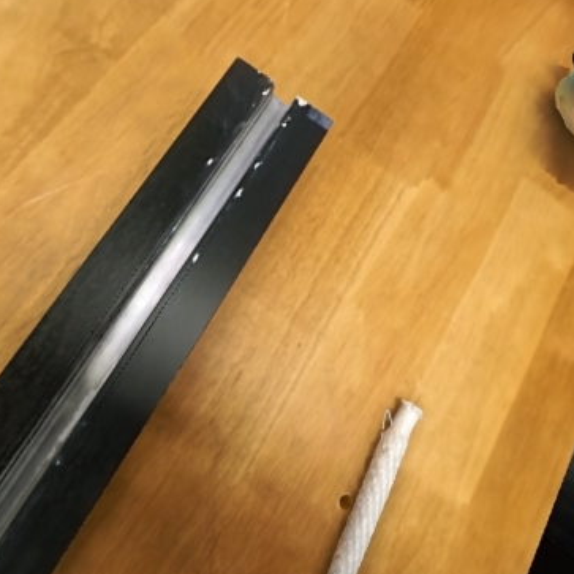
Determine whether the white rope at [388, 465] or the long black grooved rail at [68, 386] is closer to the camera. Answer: the long black grooved rail
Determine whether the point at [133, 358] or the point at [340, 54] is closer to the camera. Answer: the point at [133, 358]
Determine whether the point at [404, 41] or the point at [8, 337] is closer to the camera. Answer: the point at [8, 337]
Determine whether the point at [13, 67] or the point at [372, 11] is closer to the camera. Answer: the point at [13, 67]
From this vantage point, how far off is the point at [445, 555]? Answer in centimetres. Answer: 27.0 centimetres
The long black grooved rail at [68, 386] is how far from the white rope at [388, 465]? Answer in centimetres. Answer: 19.8 centimetres
